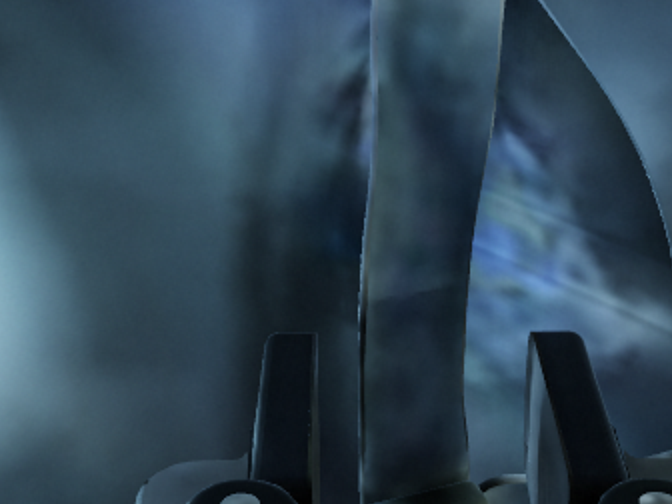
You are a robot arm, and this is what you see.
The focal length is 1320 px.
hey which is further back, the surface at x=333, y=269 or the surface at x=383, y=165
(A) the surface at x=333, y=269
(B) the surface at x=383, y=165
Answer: A
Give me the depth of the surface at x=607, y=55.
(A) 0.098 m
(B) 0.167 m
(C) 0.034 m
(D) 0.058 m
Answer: B
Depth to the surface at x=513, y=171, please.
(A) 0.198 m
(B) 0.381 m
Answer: A
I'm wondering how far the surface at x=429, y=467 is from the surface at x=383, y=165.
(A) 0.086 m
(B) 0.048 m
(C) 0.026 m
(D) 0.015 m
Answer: B
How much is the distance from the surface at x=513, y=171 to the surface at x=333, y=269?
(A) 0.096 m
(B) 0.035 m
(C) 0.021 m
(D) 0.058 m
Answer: B
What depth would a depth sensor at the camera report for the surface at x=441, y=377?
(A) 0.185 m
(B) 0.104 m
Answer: A
